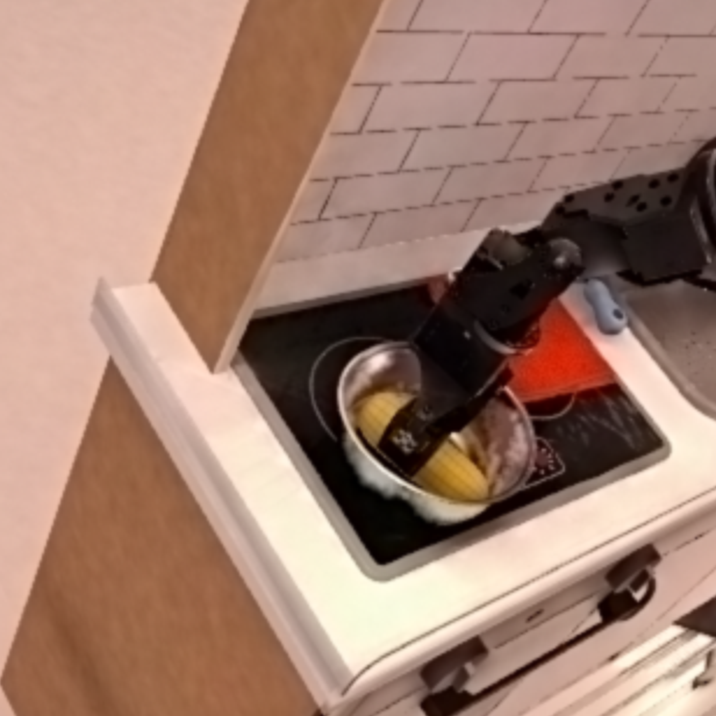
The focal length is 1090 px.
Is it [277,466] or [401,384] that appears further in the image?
[401,384]

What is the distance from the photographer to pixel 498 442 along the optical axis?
2.180 ft

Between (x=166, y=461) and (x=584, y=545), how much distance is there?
26.1 centimetres

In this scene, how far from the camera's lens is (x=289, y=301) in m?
0.716

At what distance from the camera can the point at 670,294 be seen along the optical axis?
985 millimetres

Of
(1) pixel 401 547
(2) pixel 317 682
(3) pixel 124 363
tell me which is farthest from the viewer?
(3) pixel 124 363

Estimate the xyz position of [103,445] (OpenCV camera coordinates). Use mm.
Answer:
(-164, 58, 756)

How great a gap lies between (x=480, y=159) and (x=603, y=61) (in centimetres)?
10.8

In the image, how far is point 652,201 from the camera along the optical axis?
0.464 meters

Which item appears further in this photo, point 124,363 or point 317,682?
point 124,363

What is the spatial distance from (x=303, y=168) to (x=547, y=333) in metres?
0.288

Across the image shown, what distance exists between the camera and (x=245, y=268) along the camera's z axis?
60.1 cm

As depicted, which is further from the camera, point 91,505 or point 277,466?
point 91,505

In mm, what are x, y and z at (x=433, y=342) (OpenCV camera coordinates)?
(40, -8, 580)

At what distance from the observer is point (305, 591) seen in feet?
1.902

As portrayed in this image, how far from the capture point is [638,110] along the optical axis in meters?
0.823

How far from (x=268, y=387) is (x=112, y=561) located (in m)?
0.212

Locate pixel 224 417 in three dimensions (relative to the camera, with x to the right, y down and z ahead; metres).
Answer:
(-0.073, 0.034, 0.636)

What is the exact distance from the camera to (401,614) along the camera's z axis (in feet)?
1.936

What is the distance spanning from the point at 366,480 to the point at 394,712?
0.191m

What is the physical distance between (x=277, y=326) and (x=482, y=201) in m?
0.207

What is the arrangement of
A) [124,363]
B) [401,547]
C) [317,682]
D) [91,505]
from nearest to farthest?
[317,682], [401,547], [124,363], [91,505]

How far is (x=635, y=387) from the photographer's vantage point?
790 mm
